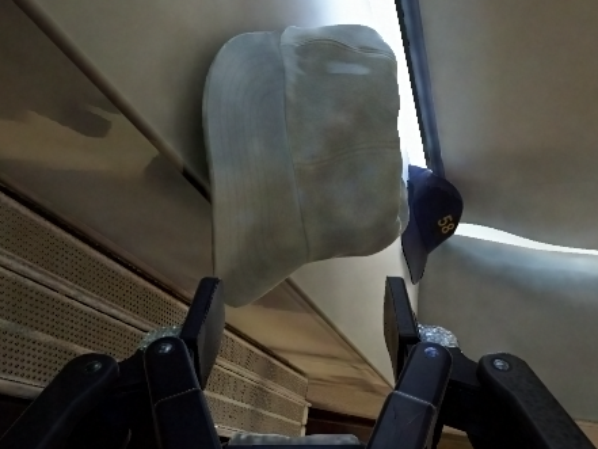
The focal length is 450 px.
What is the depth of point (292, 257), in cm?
28.6
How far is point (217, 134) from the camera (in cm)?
21.5
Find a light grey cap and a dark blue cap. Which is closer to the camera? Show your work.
Light grey cap: pixel (282, 160), depth: about 26.3 cm
Dark blue cap: pixel (429, 202), depth: about 85.1 cm
Depths: 26.3 < 85.1
Closer to the camera: light grey cap
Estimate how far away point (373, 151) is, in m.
0.30
